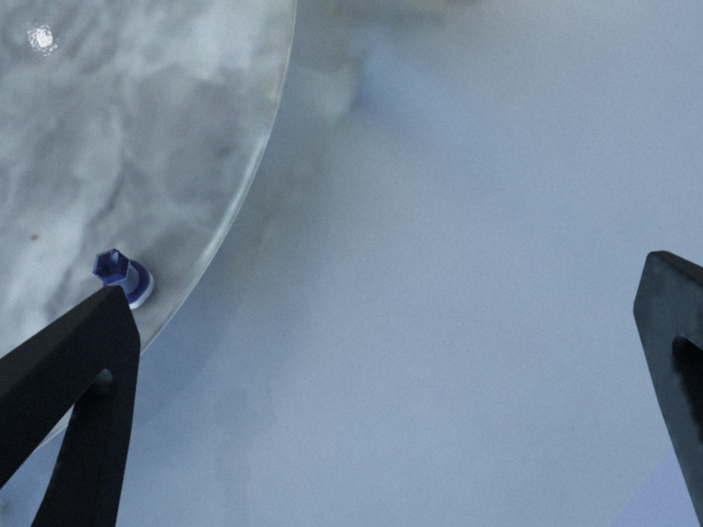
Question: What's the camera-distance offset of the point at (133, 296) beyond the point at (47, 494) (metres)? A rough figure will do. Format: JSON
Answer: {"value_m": 0.36}

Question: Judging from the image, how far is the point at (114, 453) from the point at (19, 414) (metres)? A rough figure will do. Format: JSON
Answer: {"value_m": 0.03}

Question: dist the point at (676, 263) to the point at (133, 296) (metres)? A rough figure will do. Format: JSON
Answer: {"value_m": 0.41}

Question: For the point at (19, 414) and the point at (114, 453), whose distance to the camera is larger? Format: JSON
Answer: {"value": "point at (114, 453)"}

